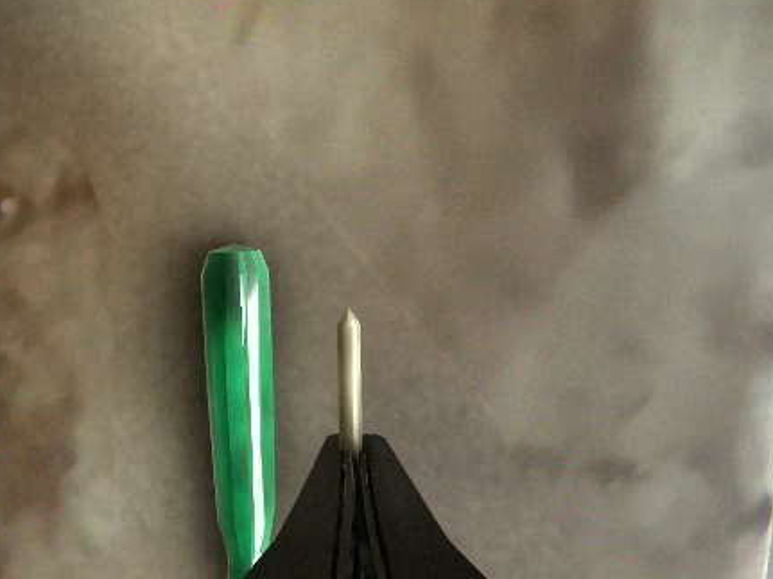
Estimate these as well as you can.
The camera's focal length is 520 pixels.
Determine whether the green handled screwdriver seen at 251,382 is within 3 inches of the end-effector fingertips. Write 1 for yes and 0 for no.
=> 1
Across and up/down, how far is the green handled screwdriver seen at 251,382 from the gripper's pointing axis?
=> left 1.0 inches and down 0.4 inches
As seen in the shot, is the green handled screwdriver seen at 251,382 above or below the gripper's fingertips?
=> above
